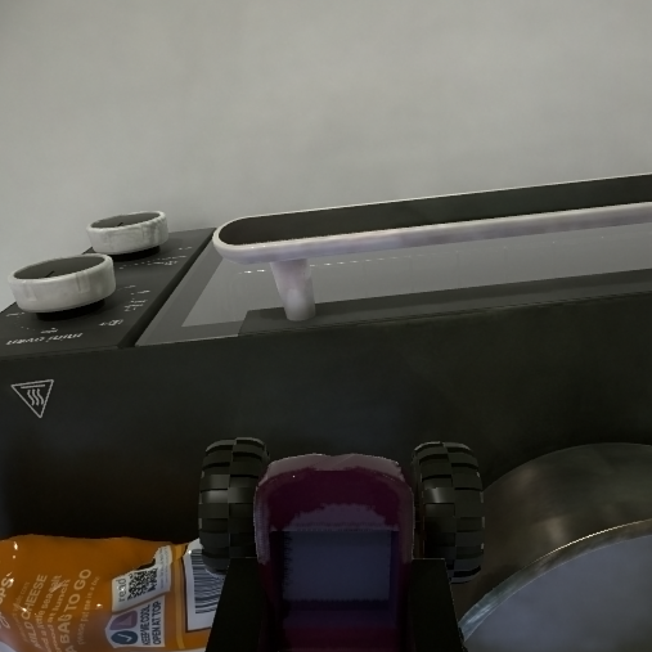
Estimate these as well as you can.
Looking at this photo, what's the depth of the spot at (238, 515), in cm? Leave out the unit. 12.5
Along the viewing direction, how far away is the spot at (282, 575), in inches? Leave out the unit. 4.3
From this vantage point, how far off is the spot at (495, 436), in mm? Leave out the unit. 253
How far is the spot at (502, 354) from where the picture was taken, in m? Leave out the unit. 0.246
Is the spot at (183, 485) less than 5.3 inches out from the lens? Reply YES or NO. NO
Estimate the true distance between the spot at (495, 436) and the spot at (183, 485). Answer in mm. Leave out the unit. 119
